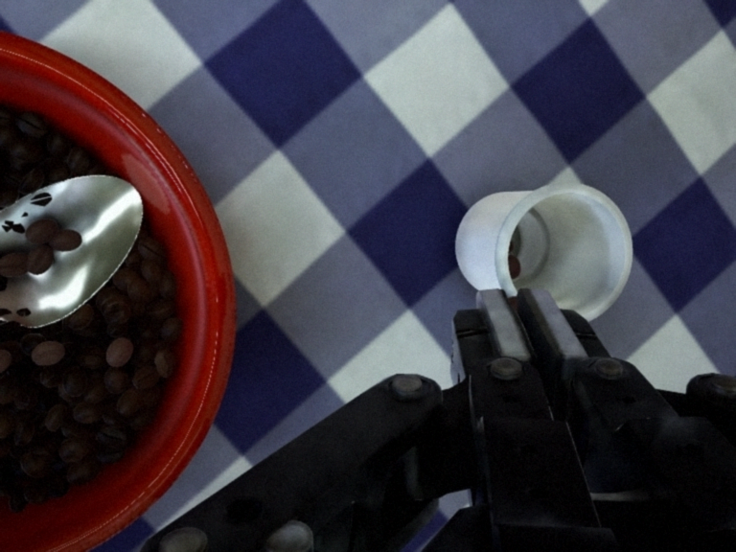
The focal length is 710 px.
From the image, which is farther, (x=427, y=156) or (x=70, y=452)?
(x=427, y=156)

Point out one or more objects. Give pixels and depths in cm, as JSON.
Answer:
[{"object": "coffee bean", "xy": [53, 351], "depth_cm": 22.3}]

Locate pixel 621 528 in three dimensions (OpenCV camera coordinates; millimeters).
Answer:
(33, 33, 91)

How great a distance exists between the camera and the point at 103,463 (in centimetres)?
23.7

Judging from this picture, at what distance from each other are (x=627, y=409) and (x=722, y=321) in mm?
221

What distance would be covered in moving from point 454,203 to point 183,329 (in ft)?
0.376

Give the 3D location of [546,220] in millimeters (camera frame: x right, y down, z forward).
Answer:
(67, -21, 265)

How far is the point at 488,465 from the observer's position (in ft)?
0.310

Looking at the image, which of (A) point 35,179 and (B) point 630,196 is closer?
(A) point 35,179

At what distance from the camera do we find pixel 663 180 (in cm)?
29.5

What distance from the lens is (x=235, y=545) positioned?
87mm

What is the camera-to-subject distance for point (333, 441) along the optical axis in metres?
0.107

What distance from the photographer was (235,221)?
26.6 cm

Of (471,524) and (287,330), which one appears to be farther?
(287,330)

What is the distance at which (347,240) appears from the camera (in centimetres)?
27.4

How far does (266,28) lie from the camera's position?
0.260 m

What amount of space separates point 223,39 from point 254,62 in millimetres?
13

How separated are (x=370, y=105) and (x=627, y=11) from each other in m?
0.112
